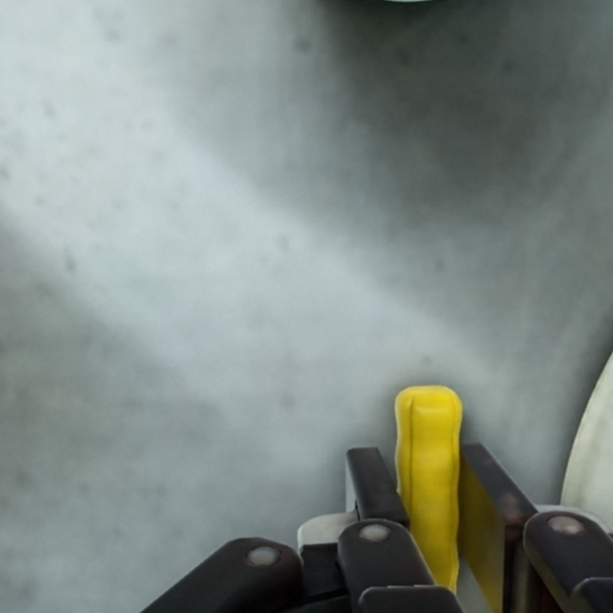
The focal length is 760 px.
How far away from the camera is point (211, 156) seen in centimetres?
15.5

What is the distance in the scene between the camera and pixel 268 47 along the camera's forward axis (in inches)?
6.01

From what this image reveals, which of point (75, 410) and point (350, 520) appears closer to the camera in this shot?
point (350, 520)

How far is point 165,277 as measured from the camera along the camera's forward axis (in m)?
0.159

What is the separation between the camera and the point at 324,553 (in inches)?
4.92

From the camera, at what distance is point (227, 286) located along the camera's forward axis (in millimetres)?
160

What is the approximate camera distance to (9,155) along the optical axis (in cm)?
15.2

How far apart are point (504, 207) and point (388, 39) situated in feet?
0.133

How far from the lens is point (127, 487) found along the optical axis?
166mm

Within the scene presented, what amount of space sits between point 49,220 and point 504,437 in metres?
0.108

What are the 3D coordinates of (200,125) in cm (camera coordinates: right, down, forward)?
(-2.1, -3.6, 15.4)

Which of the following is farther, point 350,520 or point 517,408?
point 517,408

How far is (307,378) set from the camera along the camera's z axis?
0.541 feet

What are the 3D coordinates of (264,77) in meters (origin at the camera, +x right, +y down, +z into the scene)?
(-0.009, -0.045, 0.154)

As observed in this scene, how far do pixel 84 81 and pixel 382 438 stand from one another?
0.097m

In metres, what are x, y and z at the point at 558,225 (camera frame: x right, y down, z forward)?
(0.051, -0.016, 0.163)

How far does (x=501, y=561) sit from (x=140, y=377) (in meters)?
0.081

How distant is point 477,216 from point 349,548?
0.077 metres

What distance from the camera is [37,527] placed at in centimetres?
16.6

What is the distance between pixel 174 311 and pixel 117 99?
0.044m
